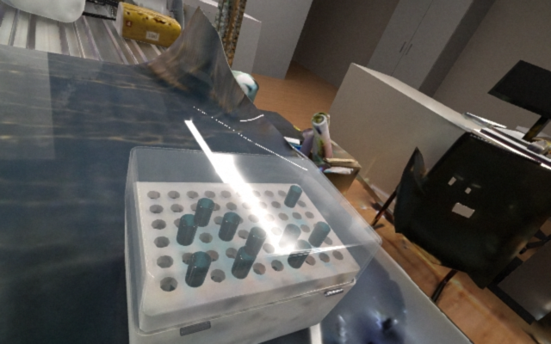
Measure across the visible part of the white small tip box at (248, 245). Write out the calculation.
Real size ≈ 12.1 cm
Edge pixels: (125, 245), (381, 245)
Apparent size = 381 - 125 = 256 px
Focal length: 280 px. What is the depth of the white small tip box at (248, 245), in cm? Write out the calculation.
Distance from the camera = focal length · real size / apparent size = 280 · 12.1 / 256 = 13.2 cm
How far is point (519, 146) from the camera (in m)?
1.174
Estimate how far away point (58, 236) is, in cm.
17.9
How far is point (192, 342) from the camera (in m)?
0.127
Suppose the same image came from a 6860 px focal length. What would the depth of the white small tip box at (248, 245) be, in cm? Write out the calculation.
Distance from the camera = focal length · real size / apparent size = 6860 · 12.1 / 256 = 324.2 cm
